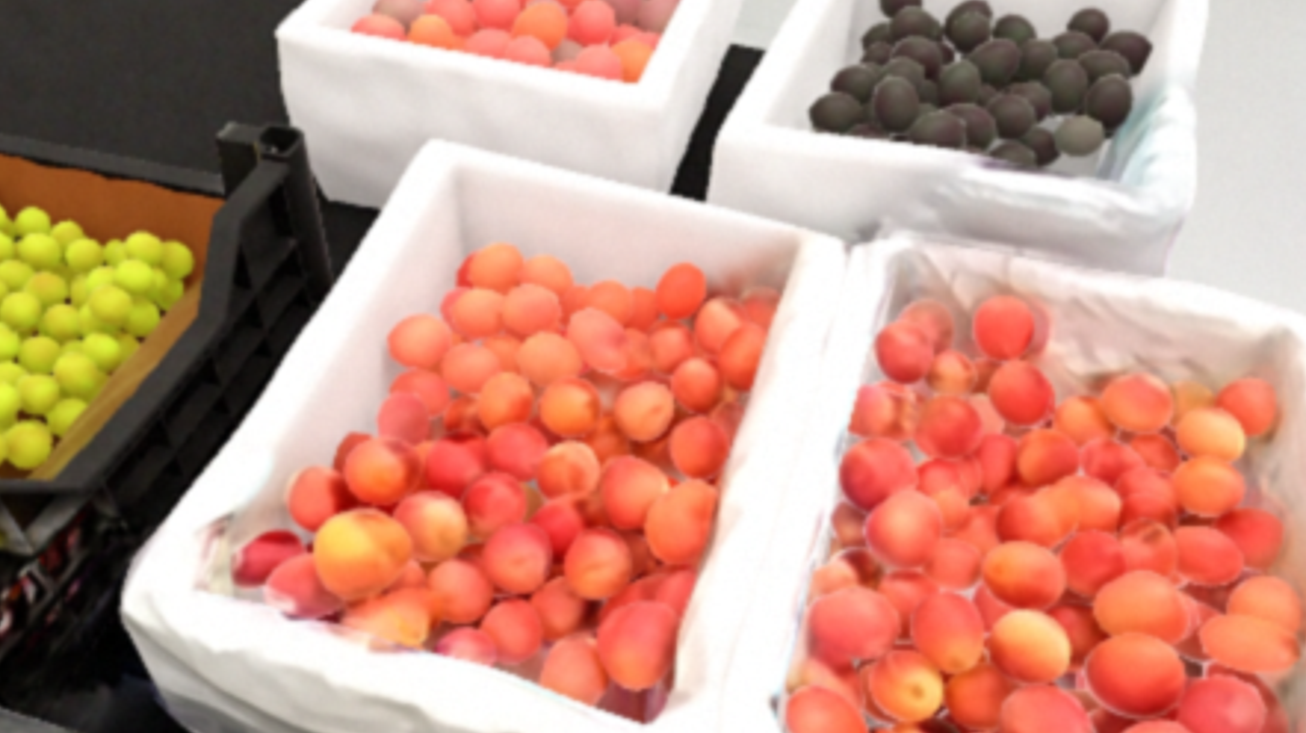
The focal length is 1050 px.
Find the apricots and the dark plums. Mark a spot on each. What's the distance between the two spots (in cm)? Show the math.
Apricots: pixel (601, 518), depth ≈ 57.1 cm
Dark plums: pixel (917, 84), depth ≈ 80.4 cm
Gap across the image ≈ 38.8 cm
Depth gap = 80.4 - 57.1 = 23.3 cm
Straight-line distance = √(gap across the image² + depth gap²) = √(38.8² + 23.3²) = 45.3 cm
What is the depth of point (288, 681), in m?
0.453
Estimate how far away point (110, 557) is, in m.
0.585
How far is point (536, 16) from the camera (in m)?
0.799
